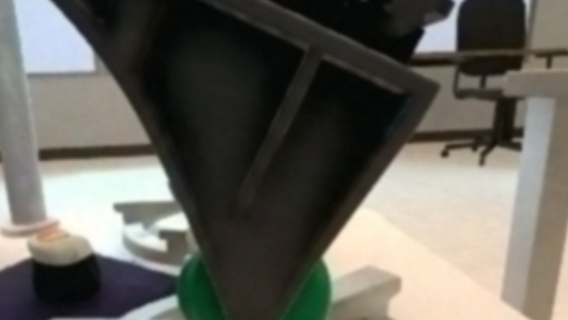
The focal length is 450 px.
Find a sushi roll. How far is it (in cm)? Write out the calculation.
Pixel: (68, 265)
Edge pixels: (61, 229), (69, 304)
Size in the image = √((69 - 61)² + (304 - 229)²) = 75 px
Actual size ≈ 3.4 cm
Depth = focal length · actual size / size in the image = 450 · 3.4 / 75 = 20.4 cm
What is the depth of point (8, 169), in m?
0.31
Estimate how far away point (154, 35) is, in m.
0.10
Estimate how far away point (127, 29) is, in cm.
9.3
